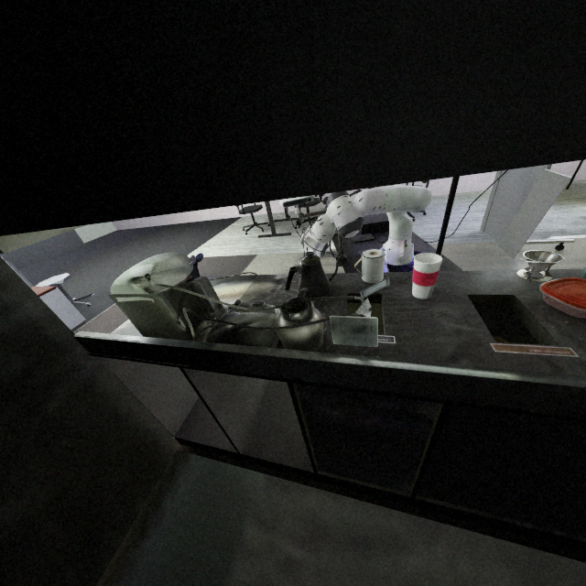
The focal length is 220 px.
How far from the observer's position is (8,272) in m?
0.731

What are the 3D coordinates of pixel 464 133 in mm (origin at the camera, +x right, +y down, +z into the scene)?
(208, -193, 272)

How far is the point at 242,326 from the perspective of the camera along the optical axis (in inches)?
28.62

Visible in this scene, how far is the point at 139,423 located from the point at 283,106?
1.484 meters

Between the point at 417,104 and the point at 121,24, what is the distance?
1.299ft

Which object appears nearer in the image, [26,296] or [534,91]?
[534,91]

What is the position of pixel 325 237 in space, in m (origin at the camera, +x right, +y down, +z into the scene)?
(0.160, -0.272, 1.105)

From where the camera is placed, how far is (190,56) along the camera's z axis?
29.6 cm

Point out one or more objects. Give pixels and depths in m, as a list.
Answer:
- white canister (368, 269): 0.985 m
- black gooseneck kettle (317, 287): 0.955 m
- red lidded food container (548, 298): 0.730 m
- silver metal coffee dripper (546, 258): 0.855 m

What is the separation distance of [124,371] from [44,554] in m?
0.639

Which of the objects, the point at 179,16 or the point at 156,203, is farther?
the point at 156,203

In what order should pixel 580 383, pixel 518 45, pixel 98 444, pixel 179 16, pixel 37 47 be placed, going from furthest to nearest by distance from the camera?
pixel 98 444
pixel 580 383
pixel 37 47
pixel 179 16
pixel 518 45

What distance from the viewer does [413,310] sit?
82.7 centimetres

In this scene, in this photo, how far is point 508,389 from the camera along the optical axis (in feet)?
1.587

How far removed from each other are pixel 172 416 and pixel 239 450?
0.466m

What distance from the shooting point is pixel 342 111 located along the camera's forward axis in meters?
0.289

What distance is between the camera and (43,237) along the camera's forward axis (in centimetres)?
75.5

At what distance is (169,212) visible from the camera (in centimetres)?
44.3
